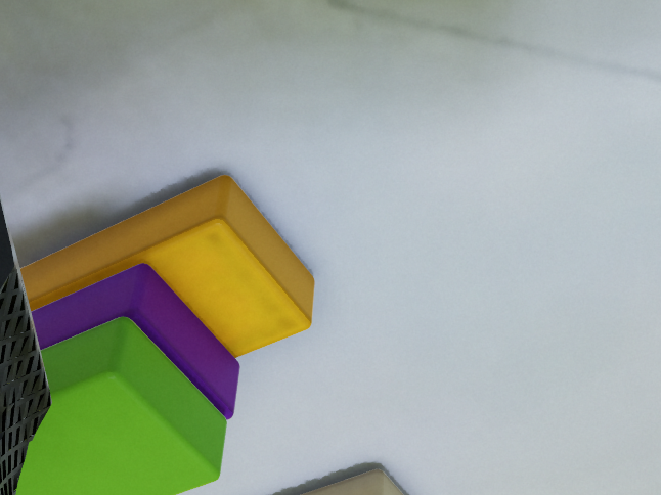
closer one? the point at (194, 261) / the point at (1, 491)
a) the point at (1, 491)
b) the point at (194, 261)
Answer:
a) the point at (1, 491)
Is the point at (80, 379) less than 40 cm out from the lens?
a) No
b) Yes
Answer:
b) Yes
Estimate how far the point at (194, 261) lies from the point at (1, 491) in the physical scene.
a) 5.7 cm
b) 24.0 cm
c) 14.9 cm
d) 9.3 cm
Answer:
d) 9.3 cm
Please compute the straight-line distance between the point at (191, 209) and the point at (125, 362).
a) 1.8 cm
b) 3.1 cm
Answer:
b) 3.1 cm
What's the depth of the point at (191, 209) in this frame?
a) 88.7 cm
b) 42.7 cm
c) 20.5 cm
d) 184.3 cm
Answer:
c) 20.5 cm
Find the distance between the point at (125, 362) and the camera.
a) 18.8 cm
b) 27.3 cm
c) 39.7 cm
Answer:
a) 18.8 cm
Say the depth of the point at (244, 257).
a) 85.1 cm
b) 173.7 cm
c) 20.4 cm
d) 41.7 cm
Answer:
c) 20.4 cm
